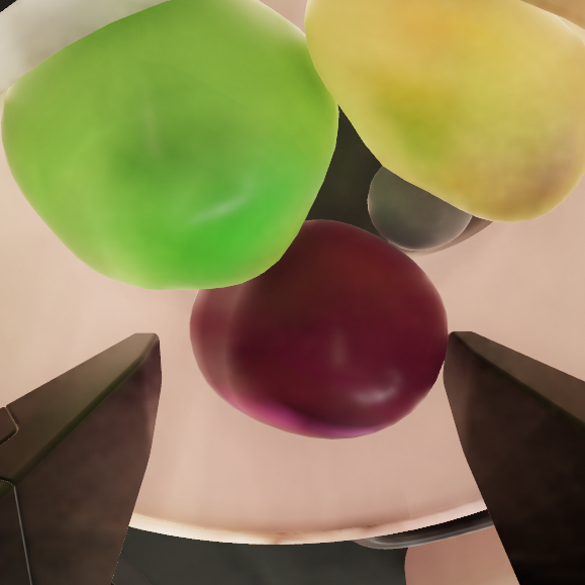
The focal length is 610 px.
### please estimate depth for point [183, 581]
(Unit: cm) Tell me briefly.
Approximately 27.9 cm.

### nearer the camera? the dark purple toy at [281, 333] or point [336, 218]
Tell me briefly.
The dark purple toy at [281, 333].

### Point [458, 567] is how far from the camera? (Unit: cm) Tell me briefly.
I'd say 22.3 cm.

### what depth is point [566, 83] at
(Unit: cm) Tell me briefly.
6.8 cm, roughly.

### Estimate how far from the lens point [412, 200] is. (Unit: cm) Tell me briefly.
I'd say 10.0 cm.

### Point [512, 493] further away than point [414, 542]? Return a boolean.
false

